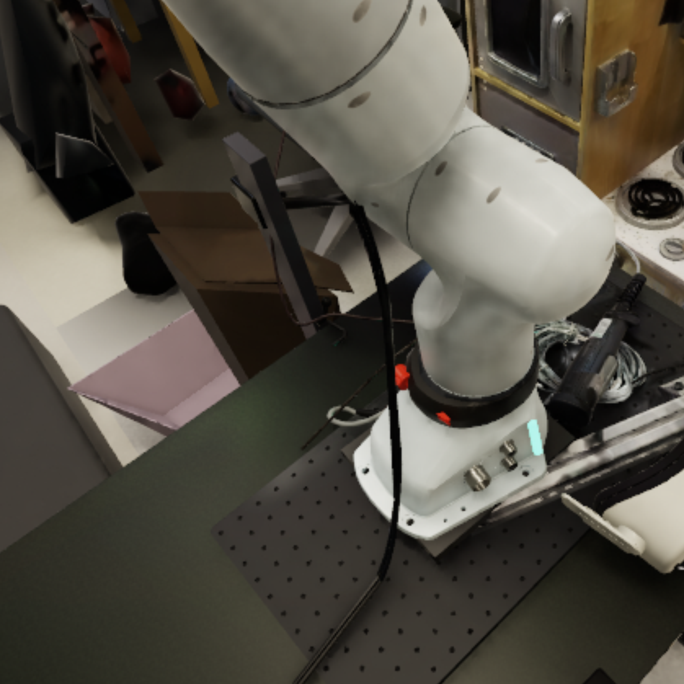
Which one's further back, the spot at 157,490 or the white vr headset at 671,485?
The spot at 157,490.
Need depth of the spot at 61,38 from the camera. Give it in millimetres. Write numbers in words.
Two thousand one hundred twenty-nine millimetres.
quick q: the spot at 413,74 under 210 millimetres from the cam? Write 1 for yes and 0 for no.
0
The spot at 666,186 and the spot at 421,639: which is further from the camera?
The spot at 666,186.
